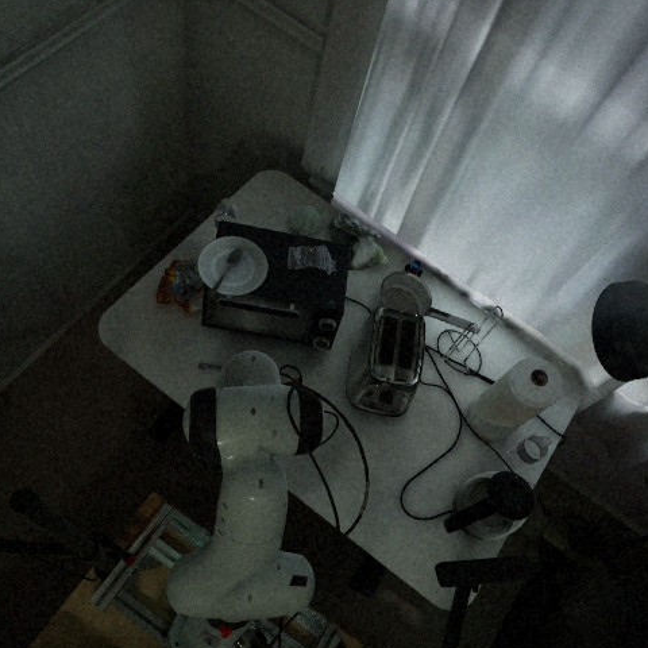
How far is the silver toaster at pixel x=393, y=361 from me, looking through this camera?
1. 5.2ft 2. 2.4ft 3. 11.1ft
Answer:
1. 5.2ft
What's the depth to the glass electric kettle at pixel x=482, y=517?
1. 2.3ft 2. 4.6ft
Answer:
2. 4.6ft
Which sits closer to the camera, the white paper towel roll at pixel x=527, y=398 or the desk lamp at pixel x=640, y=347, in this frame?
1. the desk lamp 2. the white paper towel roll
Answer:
1. the desk lamp
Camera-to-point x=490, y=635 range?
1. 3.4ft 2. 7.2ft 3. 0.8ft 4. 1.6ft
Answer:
2. 7.2ft
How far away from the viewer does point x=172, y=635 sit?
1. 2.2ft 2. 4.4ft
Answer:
2. 4.4ft
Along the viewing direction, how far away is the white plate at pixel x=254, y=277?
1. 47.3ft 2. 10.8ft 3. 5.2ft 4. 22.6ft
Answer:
3. 5.2ft
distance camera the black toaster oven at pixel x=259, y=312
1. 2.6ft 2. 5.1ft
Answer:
2. 5.1ft
